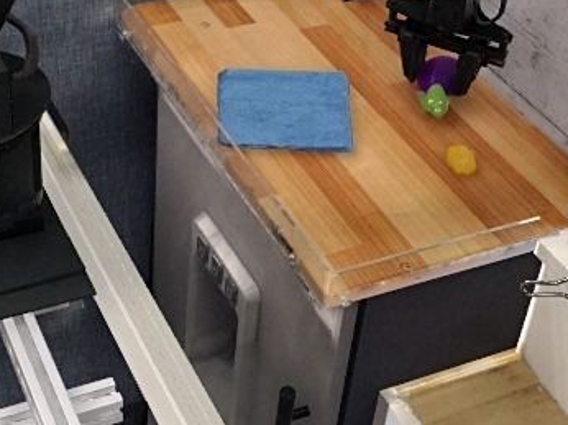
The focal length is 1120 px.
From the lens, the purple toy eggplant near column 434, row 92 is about 893 millimetres away.
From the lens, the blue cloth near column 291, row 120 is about 876 millimetres away.
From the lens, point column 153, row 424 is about 1281 millimetres away.
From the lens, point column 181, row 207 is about 1024 millimetres away.
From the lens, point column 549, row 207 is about 831 millimetres away.
